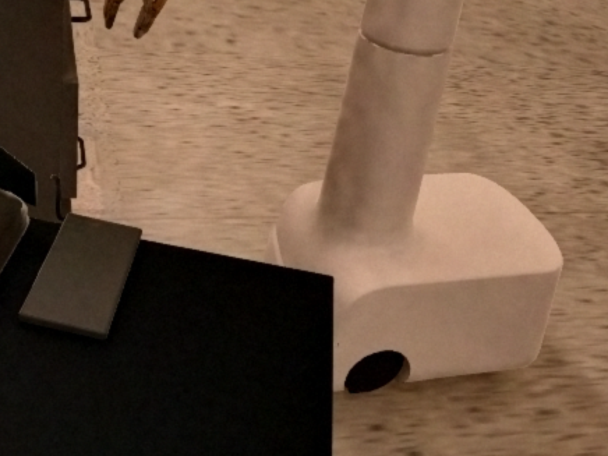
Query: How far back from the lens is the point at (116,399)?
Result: 57.9 cm.
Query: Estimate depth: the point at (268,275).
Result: 73.1 cm.
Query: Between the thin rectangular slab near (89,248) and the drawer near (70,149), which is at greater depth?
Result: The drawer.
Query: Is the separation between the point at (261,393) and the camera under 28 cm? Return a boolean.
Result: False
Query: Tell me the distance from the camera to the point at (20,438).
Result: 53.5 cm.
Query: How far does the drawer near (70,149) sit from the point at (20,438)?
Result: 42.3 cm.
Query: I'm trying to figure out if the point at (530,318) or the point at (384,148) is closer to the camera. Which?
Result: The point at (384,148).
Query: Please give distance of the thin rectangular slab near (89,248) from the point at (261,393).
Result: 21.2 cm.
